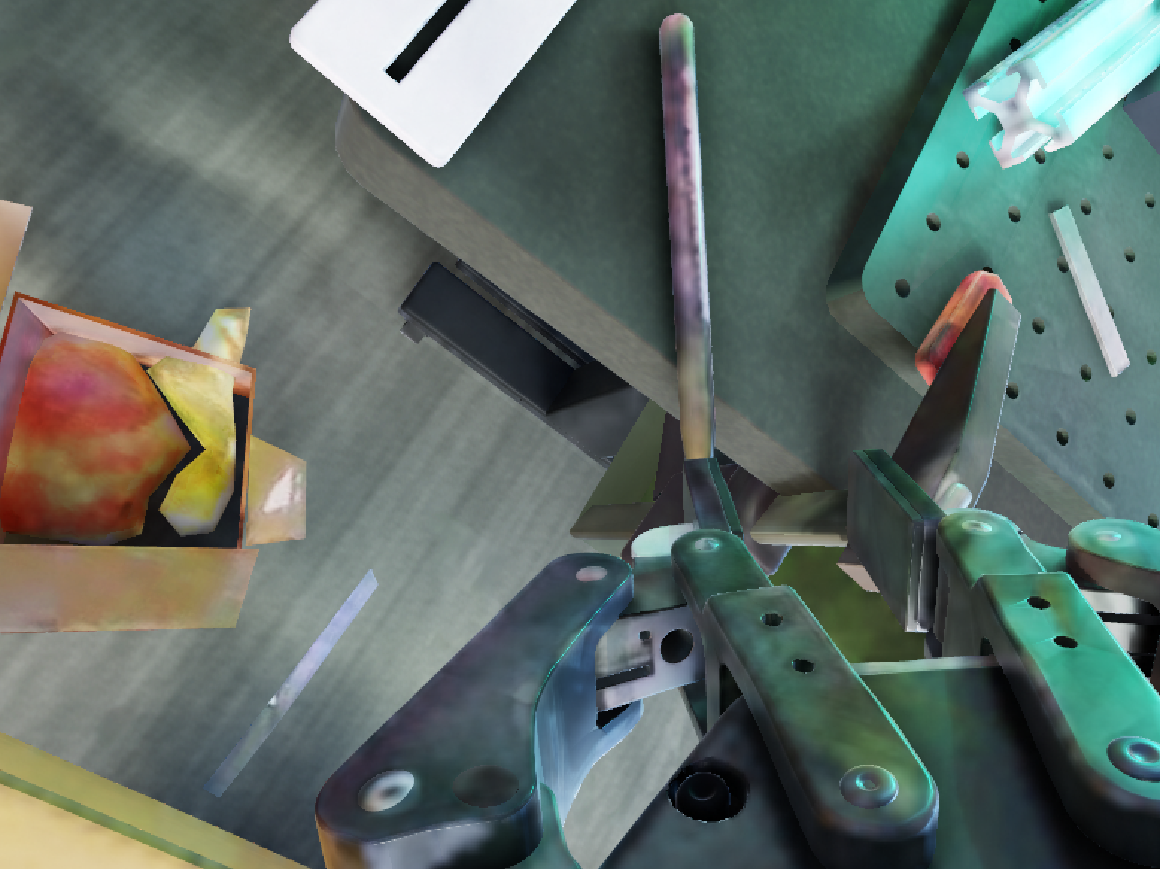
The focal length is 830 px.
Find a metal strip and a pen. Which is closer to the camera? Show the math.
Metal strip: pixel (1063, 236), depth ≈ 26.5 cm
Pen: pixel (692, 215), depth ≈ 21.3 cm
Compare the depths: 21.3 < 26.5
Answer: pen
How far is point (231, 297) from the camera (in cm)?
92.2
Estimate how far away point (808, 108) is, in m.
0.245
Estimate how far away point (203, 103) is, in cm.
92.6
